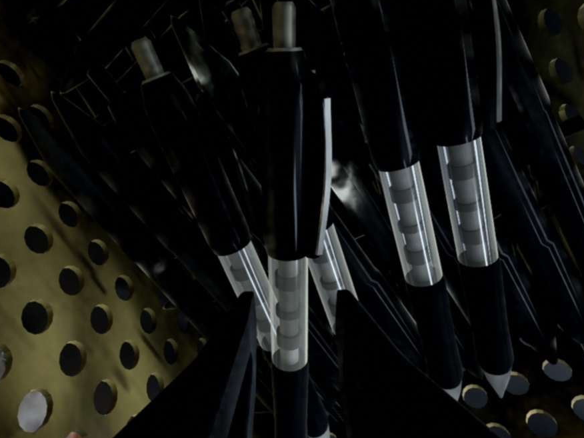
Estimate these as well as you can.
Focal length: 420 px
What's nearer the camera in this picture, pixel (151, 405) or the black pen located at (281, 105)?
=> pixel (151, 405)
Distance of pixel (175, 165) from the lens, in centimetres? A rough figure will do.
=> 10 centimetres
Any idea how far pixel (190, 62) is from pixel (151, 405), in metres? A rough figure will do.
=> 0.08 metres
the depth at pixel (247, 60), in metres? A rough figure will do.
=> 0.09 metres
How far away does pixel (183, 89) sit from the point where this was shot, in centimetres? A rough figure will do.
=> 10 centimetres
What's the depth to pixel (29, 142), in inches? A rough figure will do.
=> 5 inches
